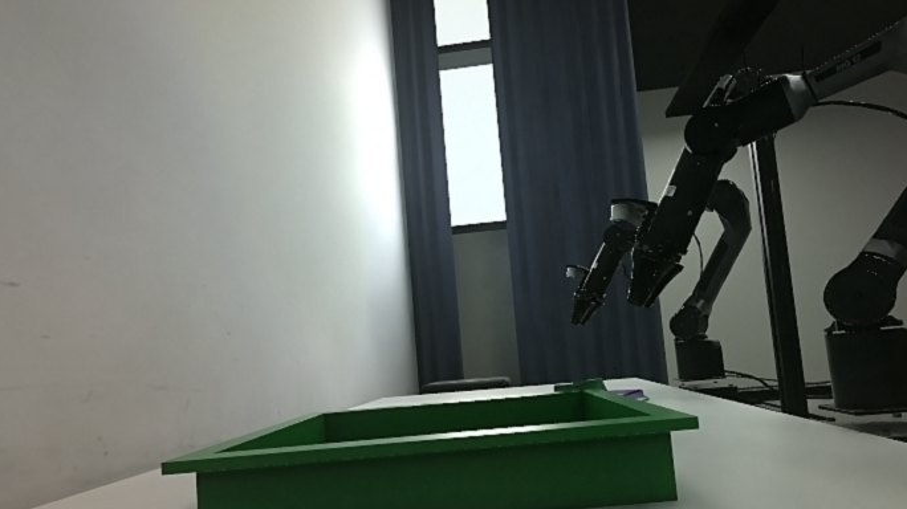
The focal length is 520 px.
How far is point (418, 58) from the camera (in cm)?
224.9
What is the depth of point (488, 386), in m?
1.835
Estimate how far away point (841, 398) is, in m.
0.566
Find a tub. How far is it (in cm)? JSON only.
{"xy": [283, 489], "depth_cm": 34.3}
